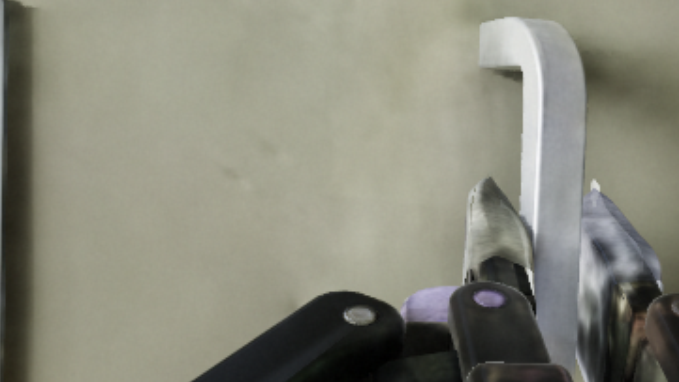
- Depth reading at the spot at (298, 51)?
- 7 inches
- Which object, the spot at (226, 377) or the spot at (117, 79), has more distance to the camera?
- The spot at (117, 79)
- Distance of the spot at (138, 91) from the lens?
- 7 inches
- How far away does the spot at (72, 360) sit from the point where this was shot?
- 7 inches
